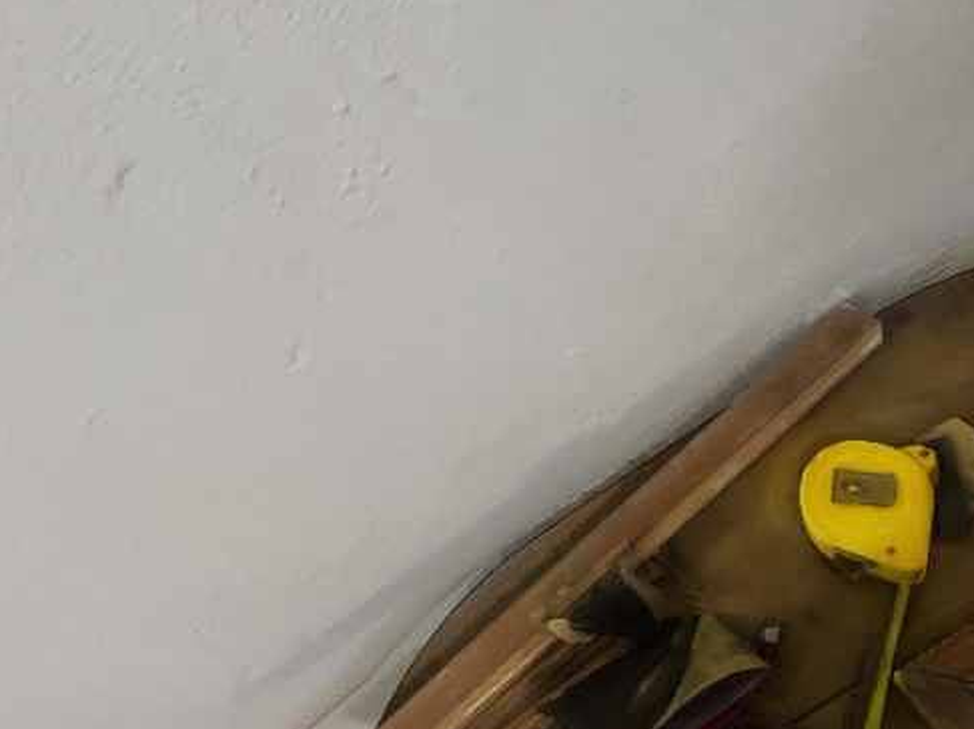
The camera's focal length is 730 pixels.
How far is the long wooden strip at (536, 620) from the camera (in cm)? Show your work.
Real size ~ 4.3 cm
Opposite edges: (517, 600), (556, 642)
Size in pixels = sqrt((556 - 517)**2 + (642 - 600)**2) = 57 px
Depth = focal length * real size / size in pixels = 730 * 4.3 / 57 = 55.1 cm
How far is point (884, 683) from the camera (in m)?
0.468
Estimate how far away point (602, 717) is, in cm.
52.9
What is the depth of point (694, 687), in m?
0.456
